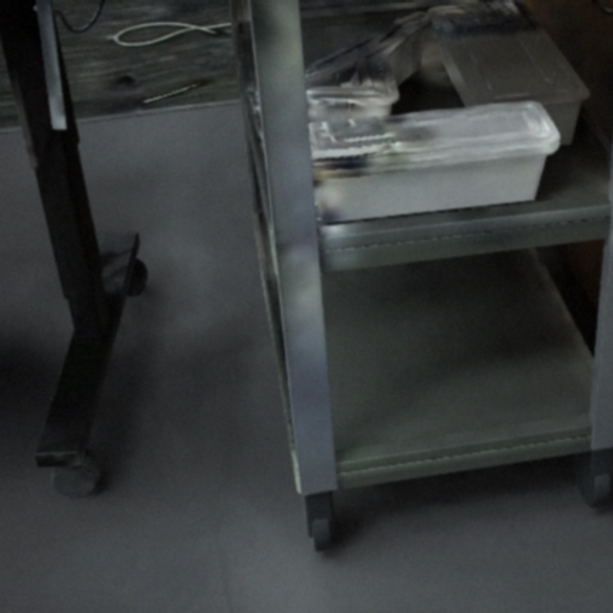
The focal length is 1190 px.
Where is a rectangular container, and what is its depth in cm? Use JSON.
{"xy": [407, 144], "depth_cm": 130.7}
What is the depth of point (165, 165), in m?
2.456
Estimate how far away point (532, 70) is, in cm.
152.0
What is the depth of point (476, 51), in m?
1.561
